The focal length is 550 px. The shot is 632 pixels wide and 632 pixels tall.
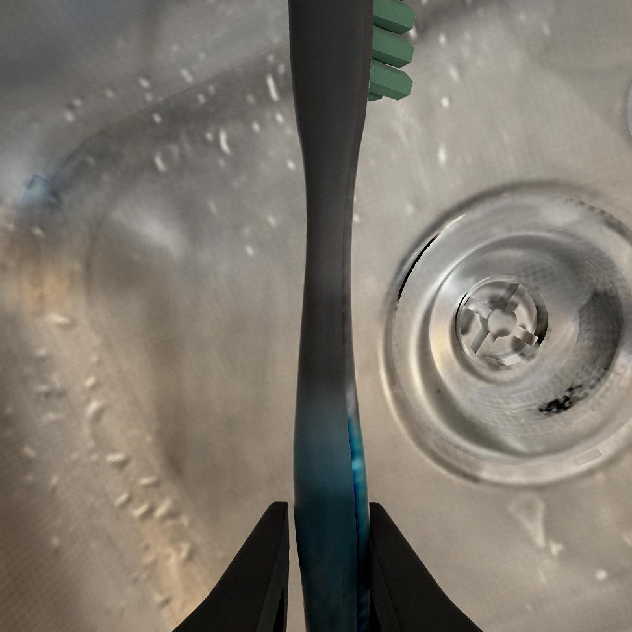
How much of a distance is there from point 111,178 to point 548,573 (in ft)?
0.80

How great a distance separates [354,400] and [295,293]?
0.14 metres

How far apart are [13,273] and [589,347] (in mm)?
246

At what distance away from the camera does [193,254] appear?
0.22 meters

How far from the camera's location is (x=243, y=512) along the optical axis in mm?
234

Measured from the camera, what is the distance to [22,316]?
0.679ft

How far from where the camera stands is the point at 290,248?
222 mm

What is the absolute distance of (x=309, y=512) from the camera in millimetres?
88

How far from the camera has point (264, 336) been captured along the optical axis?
227 mm

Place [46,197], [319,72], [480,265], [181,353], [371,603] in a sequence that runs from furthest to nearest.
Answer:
1. [480,265]
2. [181,353]
3. [46,197]
4. [371,603]
5. [319,72]

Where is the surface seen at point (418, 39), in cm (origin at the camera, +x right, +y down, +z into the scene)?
(3.8, -10.2, 20.5)

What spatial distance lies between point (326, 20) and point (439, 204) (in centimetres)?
16.3

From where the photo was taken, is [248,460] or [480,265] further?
[480,265]

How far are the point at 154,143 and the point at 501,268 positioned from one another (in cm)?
16.3

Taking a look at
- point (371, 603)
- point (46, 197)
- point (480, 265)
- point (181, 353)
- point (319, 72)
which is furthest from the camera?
point (480, 265)

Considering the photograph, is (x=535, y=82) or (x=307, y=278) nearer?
(x=307, y=278)

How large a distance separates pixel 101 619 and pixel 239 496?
66 mm

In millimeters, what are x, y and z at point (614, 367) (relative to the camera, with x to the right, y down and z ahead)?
(129, 23, 240)

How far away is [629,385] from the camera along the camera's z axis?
9.29 inches

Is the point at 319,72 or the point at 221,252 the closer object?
the point at 319,72

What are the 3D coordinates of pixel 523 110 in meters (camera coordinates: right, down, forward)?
(0.080, -0.079, 0.215)

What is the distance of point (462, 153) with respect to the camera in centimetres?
21.9

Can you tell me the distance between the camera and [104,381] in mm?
222
